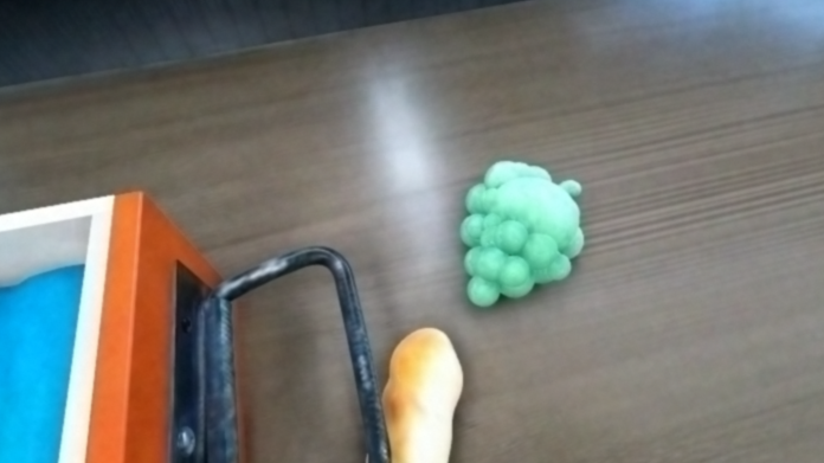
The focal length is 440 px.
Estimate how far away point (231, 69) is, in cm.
30.1
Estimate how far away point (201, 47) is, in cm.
43.7
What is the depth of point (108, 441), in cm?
10.7
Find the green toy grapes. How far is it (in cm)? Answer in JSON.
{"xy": [523, 203], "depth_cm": 19.9}
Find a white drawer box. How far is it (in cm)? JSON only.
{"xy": [184, 437], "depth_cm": 13.1}
